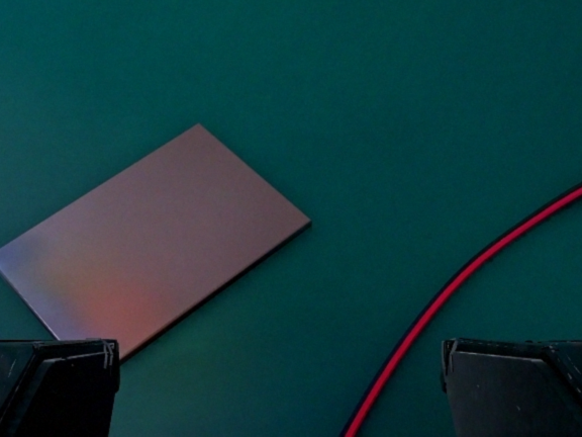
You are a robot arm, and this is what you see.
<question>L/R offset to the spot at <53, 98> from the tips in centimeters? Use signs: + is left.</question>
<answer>8</answer>
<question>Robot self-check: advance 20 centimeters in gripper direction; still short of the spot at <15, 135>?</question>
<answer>yes</answer>
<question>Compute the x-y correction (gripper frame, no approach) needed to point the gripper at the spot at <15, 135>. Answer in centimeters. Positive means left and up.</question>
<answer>(9, -2)</answer>
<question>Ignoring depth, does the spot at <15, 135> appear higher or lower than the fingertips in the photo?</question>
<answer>higher</answer>
